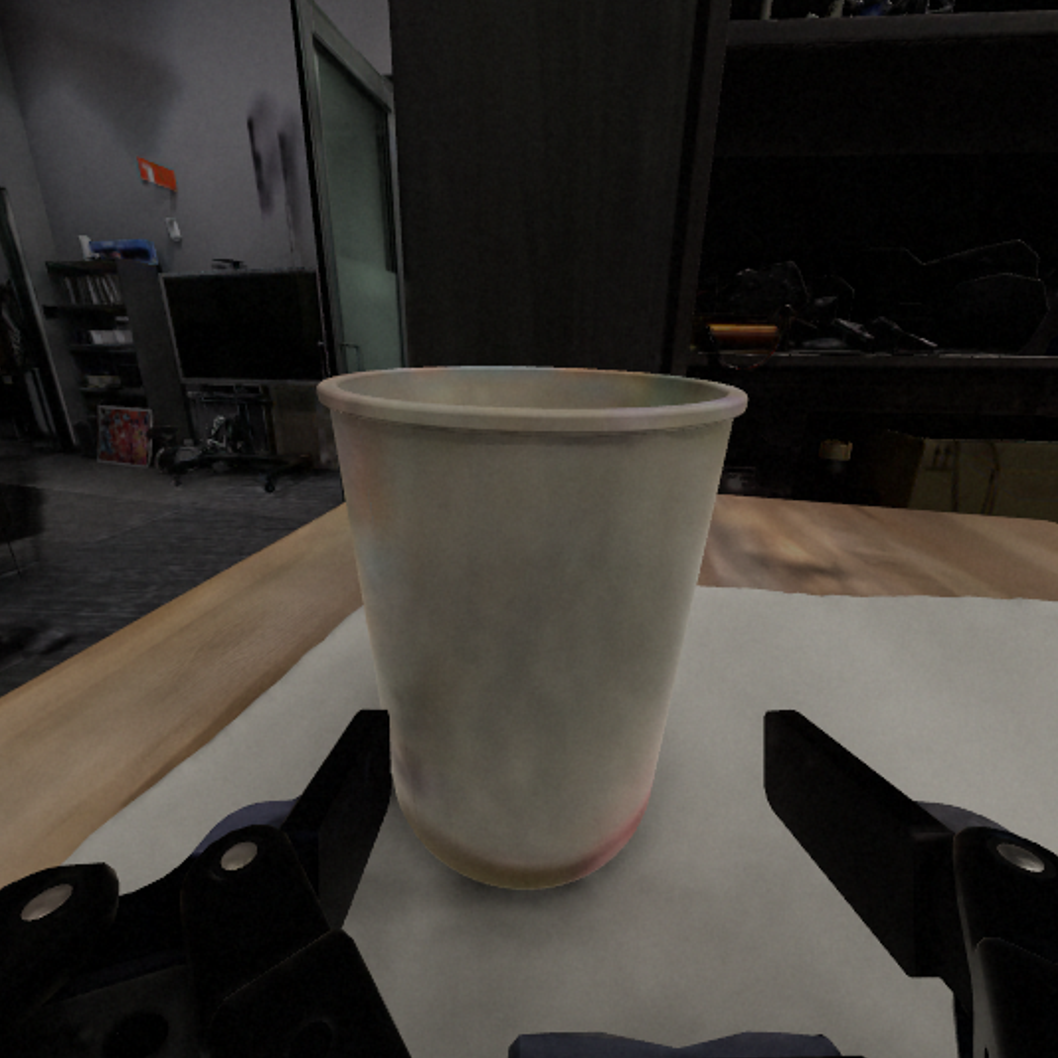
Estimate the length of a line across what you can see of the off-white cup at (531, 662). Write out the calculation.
Actual size ≈ 14.5 cm
Edges: (531, 367), (531, 889)
Size in the image = 889 - 367 = 522 px
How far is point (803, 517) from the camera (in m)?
0.375
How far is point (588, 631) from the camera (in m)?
0.082
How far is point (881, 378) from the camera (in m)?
0.981
